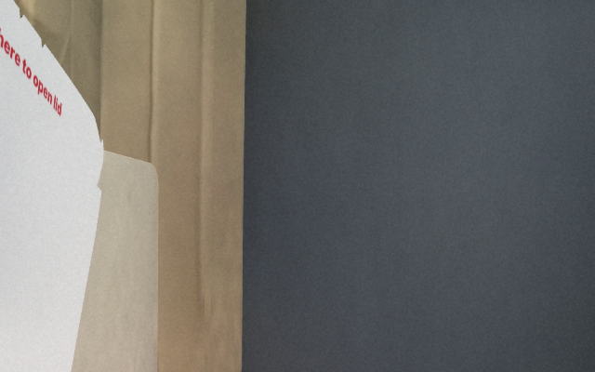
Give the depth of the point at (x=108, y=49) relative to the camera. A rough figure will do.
About 1.84 meters

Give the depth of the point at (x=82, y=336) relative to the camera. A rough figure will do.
About 0.75 meters

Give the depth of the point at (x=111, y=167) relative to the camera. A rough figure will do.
About 0.87 meters

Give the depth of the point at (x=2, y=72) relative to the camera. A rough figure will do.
About 0.33 meters

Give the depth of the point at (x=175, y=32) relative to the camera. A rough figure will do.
About 2.00 meters

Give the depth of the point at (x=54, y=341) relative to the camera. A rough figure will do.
About 0.43 meters

